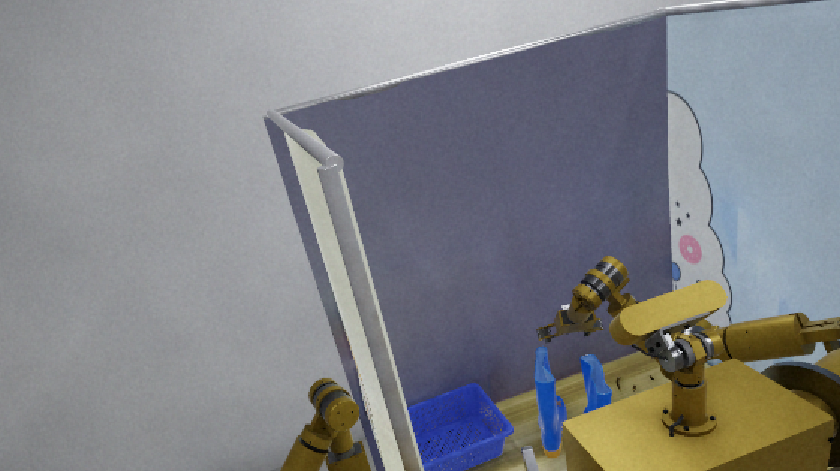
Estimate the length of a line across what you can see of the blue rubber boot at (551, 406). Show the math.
True size ≈ 28.6 cm
Edges: (547, 352), (555, 457)
Size in pixels = √((555 − 547)² + (457 − 352)²) = 105 px
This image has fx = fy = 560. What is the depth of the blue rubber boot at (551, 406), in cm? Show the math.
Distance = focal length × true size ÷ size in pixels = 560 × 28.6 ÷ 105 = 152.5 cm
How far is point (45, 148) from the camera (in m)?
2.066
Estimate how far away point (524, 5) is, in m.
2.318
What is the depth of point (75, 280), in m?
2.271
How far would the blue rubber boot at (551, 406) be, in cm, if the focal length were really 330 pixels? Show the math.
Distance = focal length × true size ÷ size in pixels = 330 × 28.6 ÷ 105 = 89.9 cm
